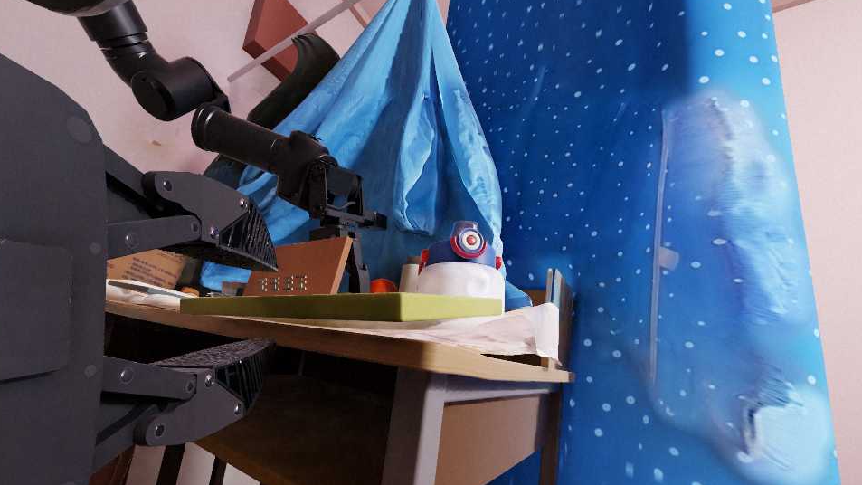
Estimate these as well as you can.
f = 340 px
In gripper coordinates, how is point (496, 454) offset from the fingertips? A rough figure will do. right by 16 cm / down by 16 cm / forward by 17 cm
Report fingertip-to-point (279, 331) range. A rough figure will do. 4 cm
In its own camera frame, must the tool tip rise or drop to point straight at point (475, 466)? down
How far does the hand have to reach forward to get level with point (475, 466)? A rough figure will do. 12 cm
